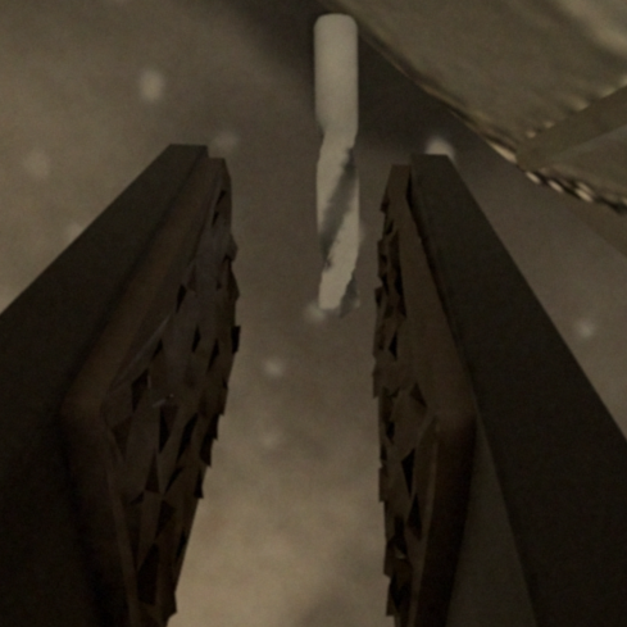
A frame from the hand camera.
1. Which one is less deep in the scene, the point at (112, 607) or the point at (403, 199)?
The point at (112, 607), I think.
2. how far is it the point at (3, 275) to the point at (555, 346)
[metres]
Approximately 0.077 m.
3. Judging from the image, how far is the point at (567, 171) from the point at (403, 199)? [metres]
Just about 0.025 m.
